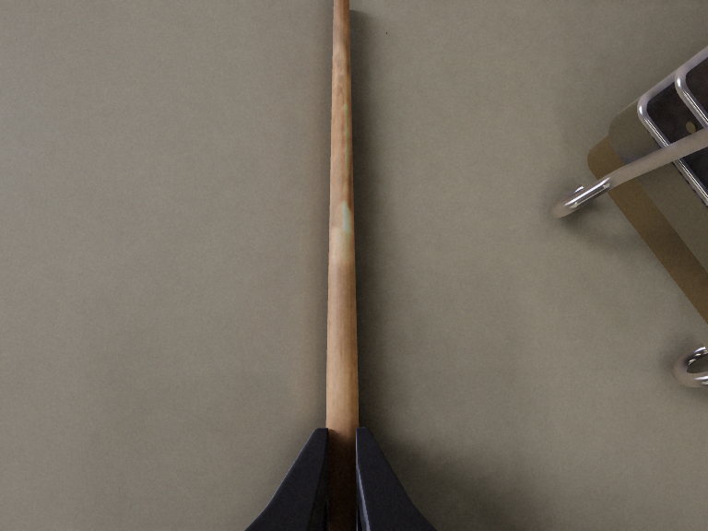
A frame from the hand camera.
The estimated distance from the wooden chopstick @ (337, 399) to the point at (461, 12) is 4.5 inches.
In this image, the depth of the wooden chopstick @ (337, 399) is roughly 4.1 inches.
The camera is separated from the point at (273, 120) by 4.7 inches.
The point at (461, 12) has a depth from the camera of 5.2 inches.
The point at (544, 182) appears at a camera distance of 5.0 inches.
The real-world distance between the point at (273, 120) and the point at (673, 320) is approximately 4.9 inches.
